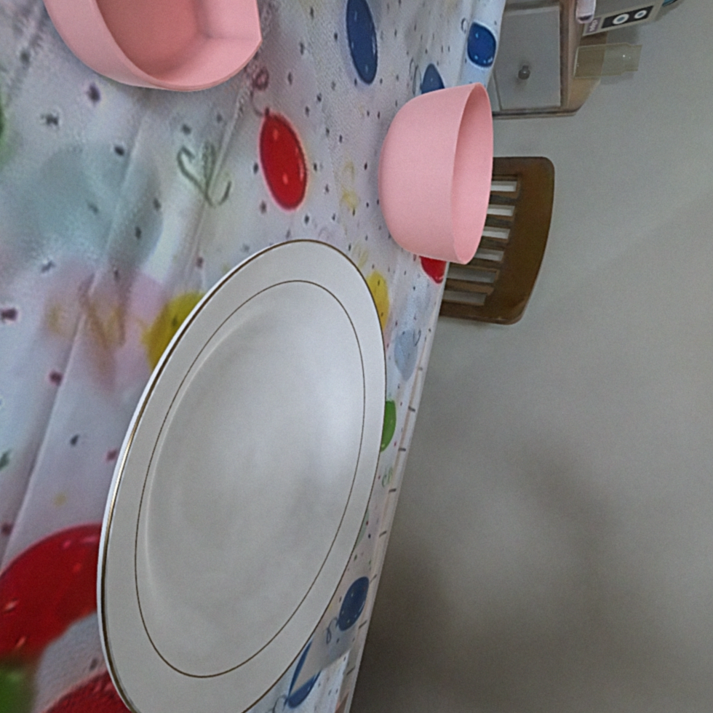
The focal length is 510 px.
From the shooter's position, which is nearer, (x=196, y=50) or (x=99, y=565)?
(x=99, y=565)

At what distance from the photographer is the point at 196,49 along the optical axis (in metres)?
0.167

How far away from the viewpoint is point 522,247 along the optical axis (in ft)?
3.456

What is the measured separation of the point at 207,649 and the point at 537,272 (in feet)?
3.141

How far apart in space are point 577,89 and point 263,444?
47.83 inches

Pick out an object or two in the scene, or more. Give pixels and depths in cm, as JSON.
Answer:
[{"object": "clear jar", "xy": [628, 57], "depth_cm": 104.9}, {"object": "pink bowl", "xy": [454, 137], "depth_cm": 27.8}, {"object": "large white plate", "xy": [279, 430], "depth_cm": 24.8}, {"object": "chair", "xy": [527, 228], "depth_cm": 106.8}]

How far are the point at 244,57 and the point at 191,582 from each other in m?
0.194

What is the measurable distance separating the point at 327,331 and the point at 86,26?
158 mm

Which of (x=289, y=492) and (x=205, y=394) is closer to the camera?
(x=205, y=394)

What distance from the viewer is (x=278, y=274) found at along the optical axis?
0.191m

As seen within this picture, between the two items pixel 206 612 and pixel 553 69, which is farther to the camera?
pixel 553 69

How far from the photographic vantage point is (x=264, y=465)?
24.0cm

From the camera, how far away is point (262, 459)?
0.237 m

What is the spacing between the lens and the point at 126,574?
143 mm

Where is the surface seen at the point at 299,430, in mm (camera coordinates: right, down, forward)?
(-31, 40, 269)

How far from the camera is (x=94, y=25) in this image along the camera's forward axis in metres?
0.117

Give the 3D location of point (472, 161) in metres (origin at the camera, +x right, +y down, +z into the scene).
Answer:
(0.085, -0.142, 0.371)

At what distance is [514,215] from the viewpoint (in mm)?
1093
